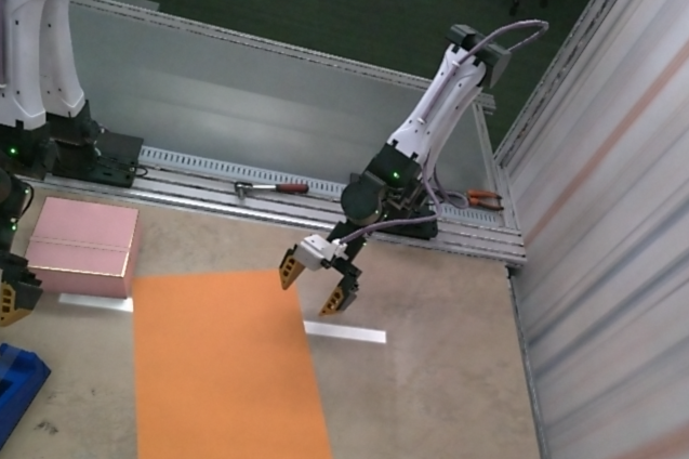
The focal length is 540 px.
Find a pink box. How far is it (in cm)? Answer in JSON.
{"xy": [63, 246], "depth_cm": 84.0}
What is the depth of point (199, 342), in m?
0.888
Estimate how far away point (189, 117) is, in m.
1.159
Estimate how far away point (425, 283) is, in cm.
109.0
